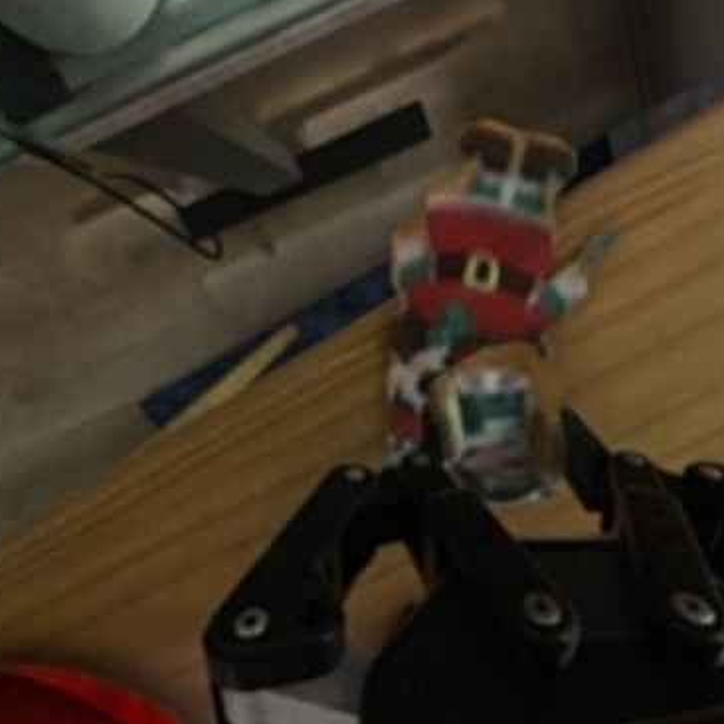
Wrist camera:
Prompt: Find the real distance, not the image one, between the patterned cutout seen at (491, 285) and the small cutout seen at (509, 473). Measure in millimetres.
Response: 80

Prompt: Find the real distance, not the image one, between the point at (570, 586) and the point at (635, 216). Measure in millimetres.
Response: 159

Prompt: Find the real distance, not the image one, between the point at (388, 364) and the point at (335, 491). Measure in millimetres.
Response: 94

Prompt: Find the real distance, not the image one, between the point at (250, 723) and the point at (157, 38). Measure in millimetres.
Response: 453

